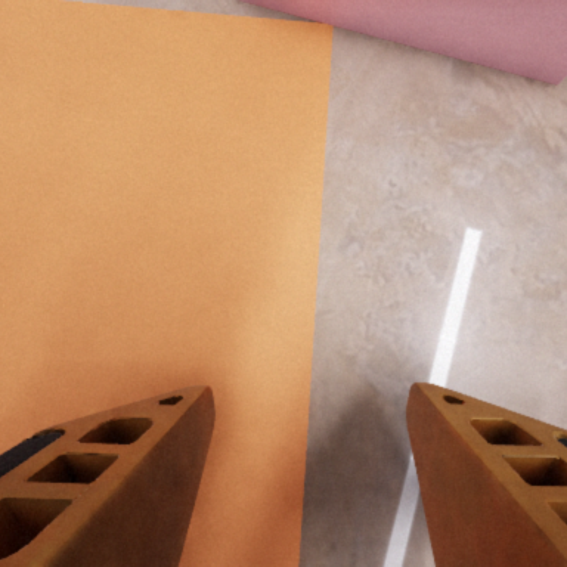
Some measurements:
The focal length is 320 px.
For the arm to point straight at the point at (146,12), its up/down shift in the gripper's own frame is 116 millimetres up.
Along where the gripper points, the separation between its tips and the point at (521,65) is 84 millimetres.
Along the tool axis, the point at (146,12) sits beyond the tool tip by 99 millimetres.
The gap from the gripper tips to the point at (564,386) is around 89 millimetres.
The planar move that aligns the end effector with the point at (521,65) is 83 millimetres to the right and 95 millimetres up.
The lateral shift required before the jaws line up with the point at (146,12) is 69 millimetres to the left.
